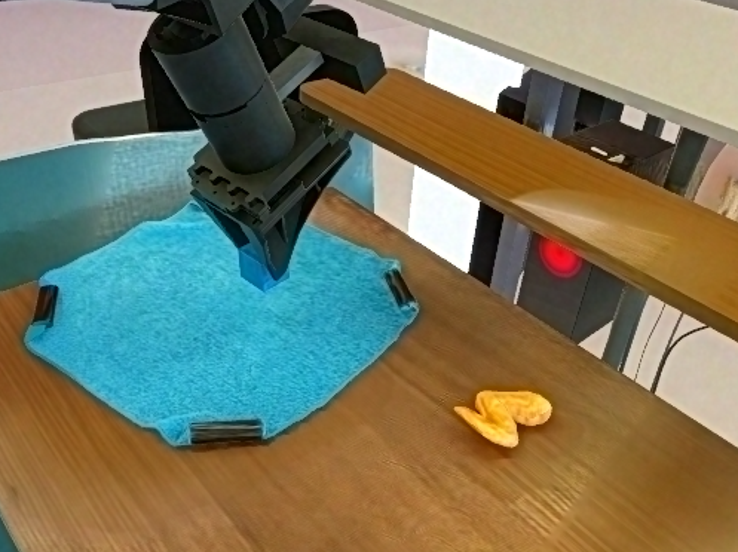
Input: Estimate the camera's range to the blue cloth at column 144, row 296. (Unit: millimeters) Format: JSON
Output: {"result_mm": 604}
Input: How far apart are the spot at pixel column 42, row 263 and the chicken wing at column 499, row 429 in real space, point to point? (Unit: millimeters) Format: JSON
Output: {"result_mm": 520}
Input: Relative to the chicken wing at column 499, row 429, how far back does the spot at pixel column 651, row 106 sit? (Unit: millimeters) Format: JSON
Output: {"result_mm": 652}
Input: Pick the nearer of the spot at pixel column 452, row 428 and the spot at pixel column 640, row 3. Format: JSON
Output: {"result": "spot at pixel column 452, row 428"}
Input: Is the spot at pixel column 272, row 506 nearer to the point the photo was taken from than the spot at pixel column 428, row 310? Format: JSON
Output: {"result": true}
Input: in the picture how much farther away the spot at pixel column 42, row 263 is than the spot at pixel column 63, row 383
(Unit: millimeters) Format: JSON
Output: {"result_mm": 215}
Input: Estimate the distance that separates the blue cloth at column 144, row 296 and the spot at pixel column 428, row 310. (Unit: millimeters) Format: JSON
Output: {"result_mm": 250}
